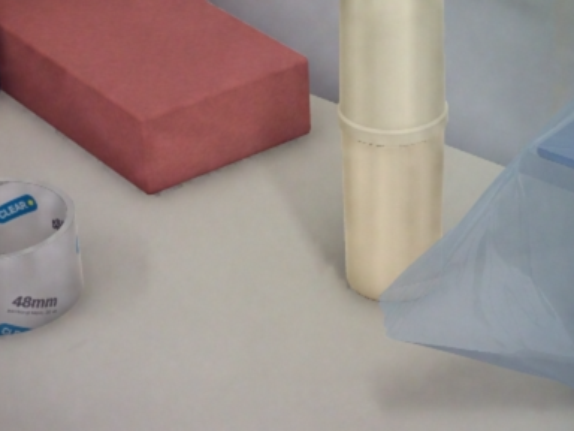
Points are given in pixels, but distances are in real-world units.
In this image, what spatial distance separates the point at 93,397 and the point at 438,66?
0.239 m

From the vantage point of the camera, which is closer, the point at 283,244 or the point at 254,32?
the point at 283,244

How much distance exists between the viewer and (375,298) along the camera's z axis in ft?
3.279

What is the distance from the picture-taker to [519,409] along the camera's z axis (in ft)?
3.006

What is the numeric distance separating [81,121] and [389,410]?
1.057 ft

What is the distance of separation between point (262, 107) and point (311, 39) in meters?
0.108

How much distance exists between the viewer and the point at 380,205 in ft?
3.174

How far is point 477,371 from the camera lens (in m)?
0.944

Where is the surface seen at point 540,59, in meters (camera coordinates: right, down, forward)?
(0.148, -0.091, 1.099)

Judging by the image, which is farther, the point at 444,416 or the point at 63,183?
the point at 63,183

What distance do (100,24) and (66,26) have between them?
22mm

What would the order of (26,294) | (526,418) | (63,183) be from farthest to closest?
(63,183) > (26,294) > (526,418)

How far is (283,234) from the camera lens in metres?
1.063

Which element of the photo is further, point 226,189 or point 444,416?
point 226,189

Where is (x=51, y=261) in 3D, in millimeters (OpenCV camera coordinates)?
(-123, 24, 979)

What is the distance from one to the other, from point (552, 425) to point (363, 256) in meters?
0.146

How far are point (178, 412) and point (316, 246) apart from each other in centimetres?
16.5

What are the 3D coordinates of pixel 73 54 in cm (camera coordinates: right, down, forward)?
(-13.1, -9.8, 114.9)

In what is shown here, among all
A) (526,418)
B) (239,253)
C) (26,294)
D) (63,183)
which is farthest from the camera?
(63,183)

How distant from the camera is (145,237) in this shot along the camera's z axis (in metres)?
1.066

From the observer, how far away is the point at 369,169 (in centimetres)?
95.9

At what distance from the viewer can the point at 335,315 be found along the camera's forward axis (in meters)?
0.992

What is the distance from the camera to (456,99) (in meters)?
1.156
